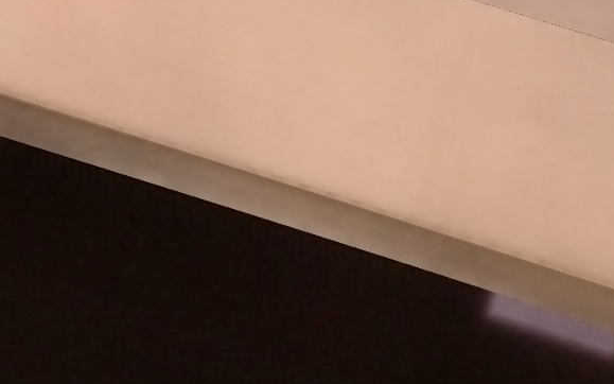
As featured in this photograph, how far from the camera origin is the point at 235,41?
183 millimetres

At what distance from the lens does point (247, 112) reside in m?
0.181

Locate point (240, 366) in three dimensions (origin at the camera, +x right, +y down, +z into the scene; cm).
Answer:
(-0.9, 2.5, 16.8)

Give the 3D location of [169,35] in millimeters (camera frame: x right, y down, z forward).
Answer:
(-21, -24, 183)

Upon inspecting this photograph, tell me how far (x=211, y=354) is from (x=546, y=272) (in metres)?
0.050

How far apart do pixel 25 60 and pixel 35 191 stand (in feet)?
0.073

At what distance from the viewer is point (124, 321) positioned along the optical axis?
0.169 metres

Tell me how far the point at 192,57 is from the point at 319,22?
0.021 m

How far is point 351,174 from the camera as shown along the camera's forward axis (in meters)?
0.178

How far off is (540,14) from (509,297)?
45 millimetres

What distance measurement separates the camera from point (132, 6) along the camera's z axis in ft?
0.605

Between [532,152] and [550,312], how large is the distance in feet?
0.083

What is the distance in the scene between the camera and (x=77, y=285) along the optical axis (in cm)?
17.1

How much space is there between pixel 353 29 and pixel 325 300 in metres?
0.044

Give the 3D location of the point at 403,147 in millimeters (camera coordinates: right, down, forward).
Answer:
(15, -7, 179)

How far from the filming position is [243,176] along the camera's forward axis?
174 millimetres

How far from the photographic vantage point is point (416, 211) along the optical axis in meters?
0.177

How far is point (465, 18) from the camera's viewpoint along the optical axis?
0.603 feet
